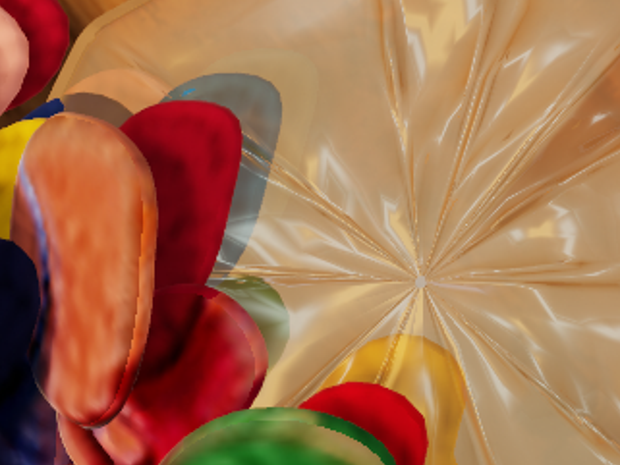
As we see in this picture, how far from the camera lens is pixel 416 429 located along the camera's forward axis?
0.11 meters

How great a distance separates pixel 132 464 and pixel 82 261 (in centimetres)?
2.7

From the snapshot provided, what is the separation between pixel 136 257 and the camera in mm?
102

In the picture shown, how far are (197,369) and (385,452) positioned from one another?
0.081ft

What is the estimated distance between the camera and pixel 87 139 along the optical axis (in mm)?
106

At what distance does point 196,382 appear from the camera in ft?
0.37

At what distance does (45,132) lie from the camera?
4.35 inches

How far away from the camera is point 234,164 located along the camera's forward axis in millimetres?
118

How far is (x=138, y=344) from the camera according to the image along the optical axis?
10.3 cm

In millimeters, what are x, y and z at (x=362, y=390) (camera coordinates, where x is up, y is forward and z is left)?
(-18, 112, -6)

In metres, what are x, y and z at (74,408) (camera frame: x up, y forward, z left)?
(-0.019, 0.108, 0.026)

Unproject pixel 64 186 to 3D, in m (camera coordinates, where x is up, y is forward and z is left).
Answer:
(0.005, 0.108, 0.026)

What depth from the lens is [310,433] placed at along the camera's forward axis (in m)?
0.10

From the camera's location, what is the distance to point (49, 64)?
0.14m
